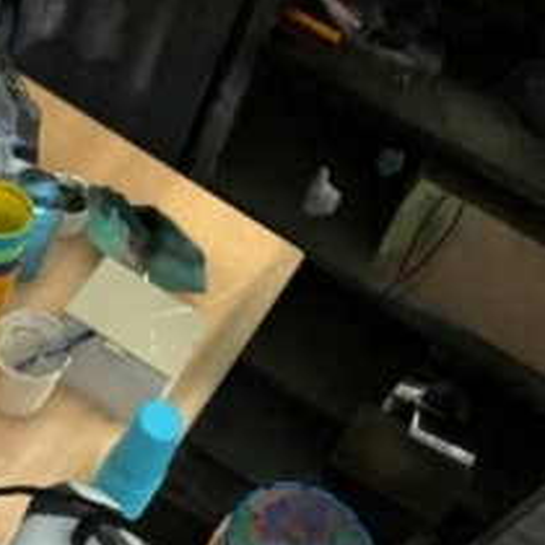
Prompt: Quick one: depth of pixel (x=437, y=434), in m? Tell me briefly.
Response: Roughly 2.15 m from the viewpoint.

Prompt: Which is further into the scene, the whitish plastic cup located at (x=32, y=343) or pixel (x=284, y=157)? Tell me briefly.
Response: Pixel (x=284, y=157), I'd say.

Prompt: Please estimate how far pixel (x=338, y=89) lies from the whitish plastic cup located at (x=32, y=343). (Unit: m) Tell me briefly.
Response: Looks like 0.76 m.

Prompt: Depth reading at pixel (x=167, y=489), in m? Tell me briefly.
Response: Maybe 2.55 m.

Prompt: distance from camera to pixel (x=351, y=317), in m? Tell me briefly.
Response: 2.53 m.

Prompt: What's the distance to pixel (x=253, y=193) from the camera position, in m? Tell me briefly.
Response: 2.12 m, roughly.

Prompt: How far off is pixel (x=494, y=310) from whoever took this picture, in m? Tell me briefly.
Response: I'd estimate 2.05 m.

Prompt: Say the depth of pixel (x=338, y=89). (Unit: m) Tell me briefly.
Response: Pixel (x=338, y=89) sits about 1.85 m away.

